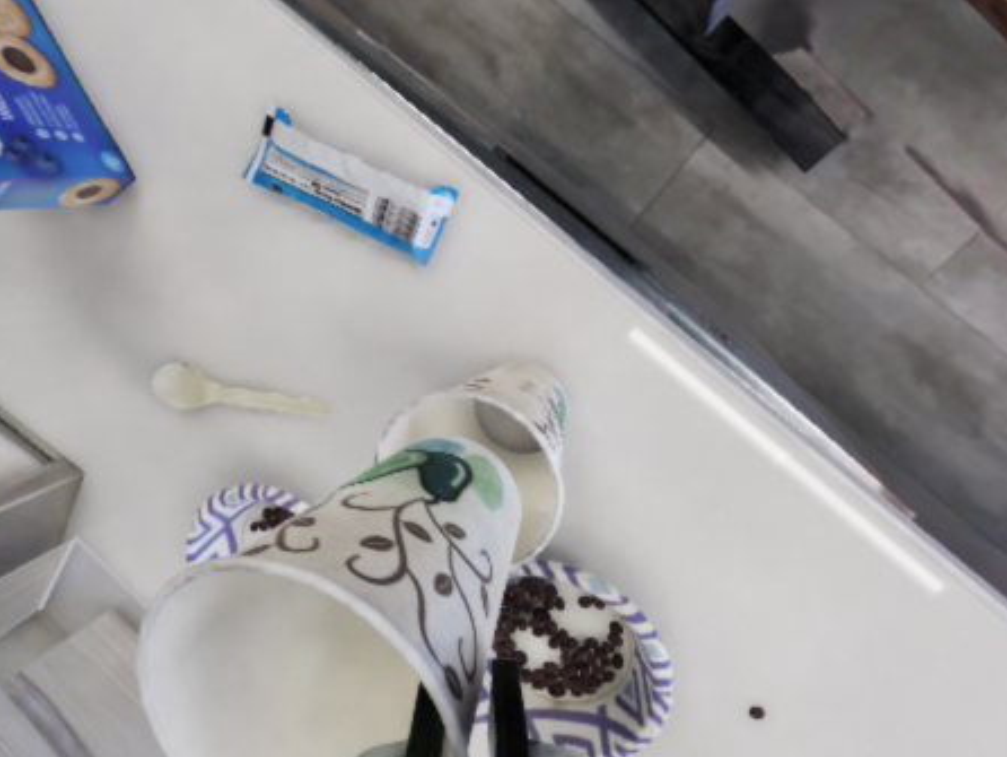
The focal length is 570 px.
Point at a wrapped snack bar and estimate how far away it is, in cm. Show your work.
Location: (283, 148)
Edges: (259, 143), (442, 229)
Span in pixels = sqrt((442 - 259)^2 + (229 - 143)^2) = 202 px
Physical span ≈ 13.3 cm
Depth = focal length * physical span / span in pixels = 570 * 13.3 / 202 = 37.5 cm
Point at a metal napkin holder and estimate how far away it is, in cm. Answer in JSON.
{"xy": [37, 518], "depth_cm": 47.1}
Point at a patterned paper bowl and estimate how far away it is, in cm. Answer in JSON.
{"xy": [640, 712], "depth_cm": 34.9}
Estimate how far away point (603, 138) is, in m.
1.106
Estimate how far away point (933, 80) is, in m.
0.937
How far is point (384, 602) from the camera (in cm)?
12.3
